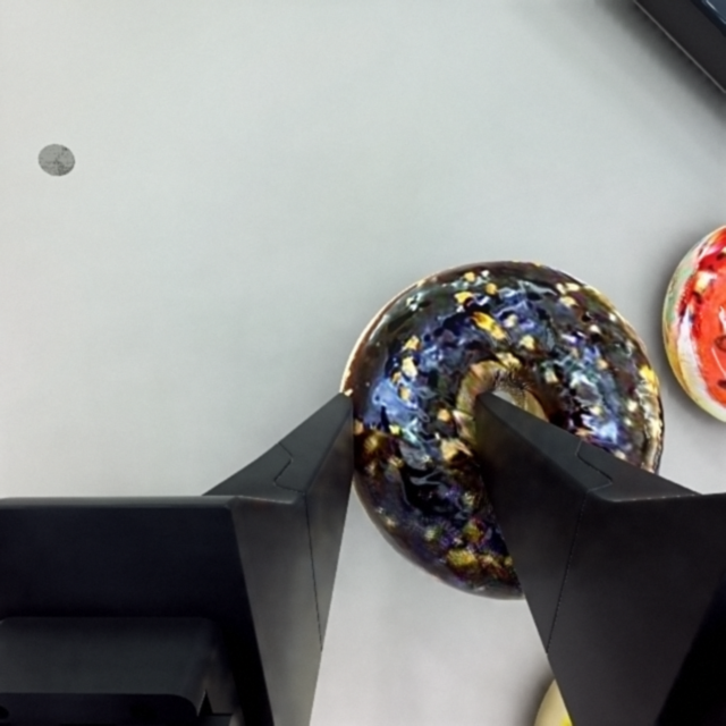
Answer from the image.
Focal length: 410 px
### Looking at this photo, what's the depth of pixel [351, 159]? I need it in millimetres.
approximately 165 mm

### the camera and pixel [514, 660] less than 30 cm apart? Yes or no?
yes

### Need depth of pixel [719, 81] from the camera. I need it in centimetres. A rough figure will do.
approximately 20 cm

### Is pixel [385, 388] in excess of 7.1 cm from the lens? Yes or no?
yes

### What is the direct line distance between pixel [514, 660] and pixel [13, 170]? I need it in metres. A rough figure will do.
approximately 0.26 m

